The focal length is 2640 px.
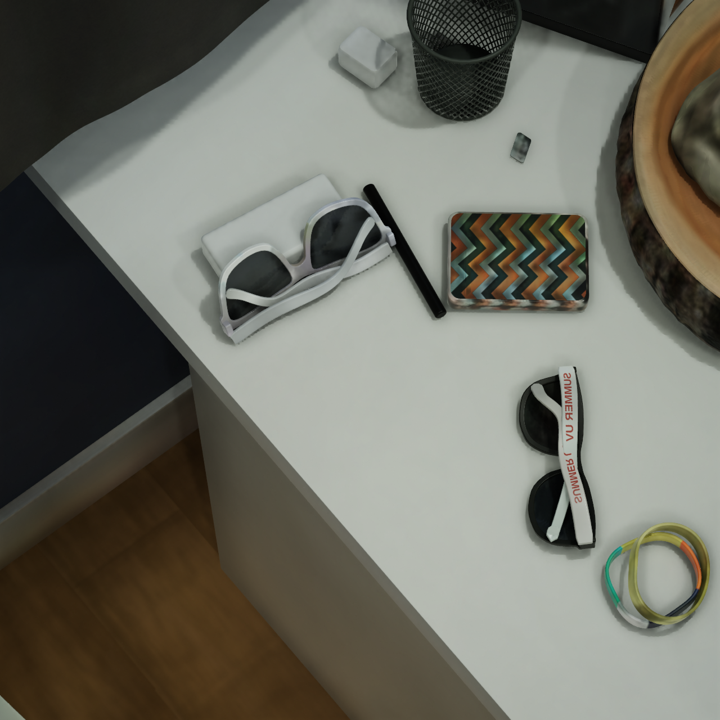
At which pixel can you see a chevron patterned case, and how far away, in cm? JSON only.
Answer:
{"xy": [522, 251], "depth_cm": 200.2}

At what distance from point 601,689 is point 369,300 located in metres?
0.352

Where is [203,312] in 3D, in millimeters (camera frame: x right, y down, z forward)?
(-118, -36, 2001)

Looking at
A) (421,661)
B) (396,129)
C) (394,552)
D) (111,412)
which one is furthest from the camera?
(111,412)

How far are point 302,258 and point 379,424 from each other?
0.145 m

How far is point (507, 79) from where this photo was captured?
82.27 inches

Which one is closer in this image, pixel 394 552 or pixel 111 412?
pixel 394 552

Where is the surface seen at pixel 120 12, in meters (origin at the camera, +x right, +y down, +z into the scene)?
(-0.165, -0.239, 1.818)

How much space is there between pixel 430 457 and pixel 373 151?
26.5 centimetres

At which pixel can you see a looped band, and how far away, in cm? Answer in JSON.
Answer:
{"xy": [674, 538], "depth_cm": 190.0}

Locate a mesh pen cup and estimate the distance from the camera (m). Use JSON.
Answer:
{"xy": [461, 89], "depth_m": 2.022}

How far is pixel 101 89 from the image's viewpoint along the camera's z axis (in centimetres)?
187.7

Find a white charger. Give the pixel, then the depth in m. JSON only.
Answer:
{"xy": [378, 57], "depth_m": 2.066}

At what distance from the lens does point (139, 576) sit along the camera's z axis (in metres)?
2.711

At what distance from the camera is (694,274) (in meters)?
1.931

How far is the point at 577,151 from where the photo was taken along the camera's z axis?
6.756 ft

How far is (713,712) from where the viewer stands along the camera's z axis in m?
1.856

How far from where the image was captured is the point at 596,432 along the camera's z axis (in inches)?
76.88

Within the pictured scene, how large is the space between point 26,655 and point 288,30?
844 millimetres

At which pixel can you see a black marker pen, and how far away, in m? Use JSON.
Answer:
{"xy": [374, 201], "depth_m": 2.031}

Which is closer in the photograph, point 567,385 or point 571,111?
point 567,385

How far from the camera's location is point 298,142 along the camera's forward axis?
6.780 feet
